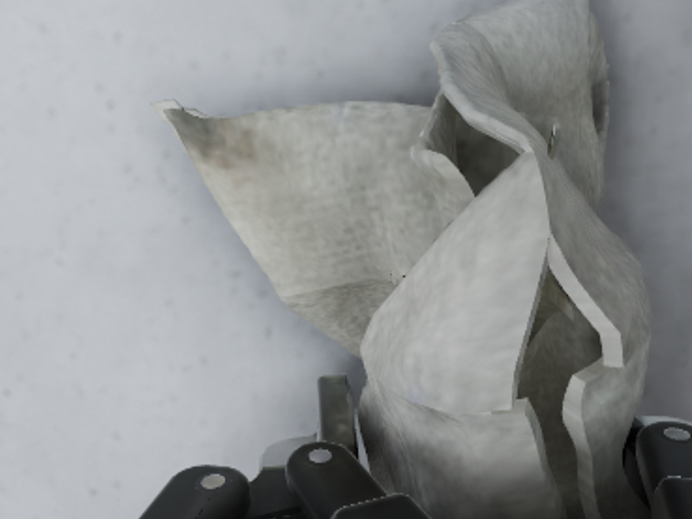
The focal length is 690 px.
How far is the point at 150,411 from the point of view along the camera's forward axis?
170 mm

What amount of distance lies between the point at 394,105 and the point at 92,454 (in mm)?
116

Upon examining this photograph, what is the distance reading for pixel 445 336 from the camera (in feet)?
0.34

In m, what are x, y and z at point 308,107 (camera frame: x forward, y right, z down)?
(0.131, -0.007, -0.028)

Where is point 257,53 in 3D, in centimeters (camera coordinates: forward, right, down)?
(14.9, -1.9, -4.4)

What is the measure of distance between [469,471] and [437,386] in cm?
1.6

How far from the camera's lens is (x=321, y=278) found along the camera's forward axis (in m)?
0.14

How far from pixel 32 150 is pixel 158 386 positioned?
0.06 metres

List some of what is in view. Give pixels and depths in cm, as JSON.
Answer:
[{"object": "crumpled cloth", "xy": [404, 238], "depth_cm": 13.0}]

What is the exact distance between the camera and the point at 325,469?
0.12 meters

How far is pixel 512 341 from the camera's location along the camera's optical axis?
0.10m

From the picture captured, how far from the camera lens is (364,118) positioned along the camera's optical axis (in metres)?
0.13

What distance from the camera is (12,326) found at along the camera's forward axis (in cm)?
16.0

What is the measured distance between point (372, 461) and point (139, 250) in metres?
0.07

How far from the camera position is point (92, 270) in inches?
6.23

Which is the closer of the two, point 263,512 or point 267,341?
point 263,512

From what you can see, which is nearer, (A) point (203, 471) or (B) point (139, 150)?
(A) point (203, 471)

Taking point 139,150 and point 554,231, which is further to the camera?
point 139,150
